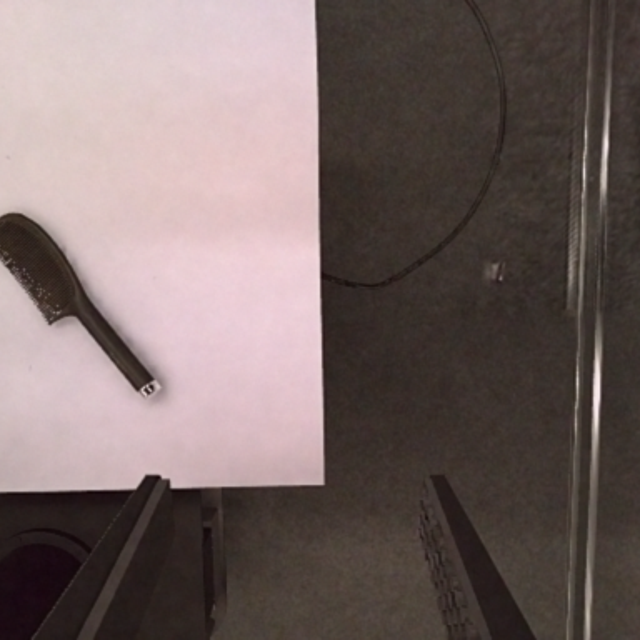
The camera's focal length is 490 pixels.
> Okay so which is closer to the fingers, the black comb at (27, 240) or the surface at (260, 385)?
surface at (260, 385)
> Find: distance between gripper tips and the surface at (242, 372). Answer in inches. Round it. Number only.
12
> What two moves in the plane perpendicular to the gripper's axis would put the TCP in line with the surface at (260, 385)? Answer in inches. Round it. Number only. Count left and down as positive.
[2, 4]
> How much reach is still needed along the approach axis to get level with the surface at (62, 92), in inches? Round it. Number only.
14
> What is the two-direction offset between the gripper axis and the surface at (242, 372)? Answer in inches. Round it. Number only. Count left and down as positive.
[2, 3]
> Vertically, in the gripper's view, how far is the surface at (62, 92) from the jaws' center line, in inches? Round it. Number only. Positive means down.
-7
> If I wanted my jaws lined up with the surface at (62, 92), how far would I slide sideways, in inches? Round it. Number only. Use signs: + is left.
9
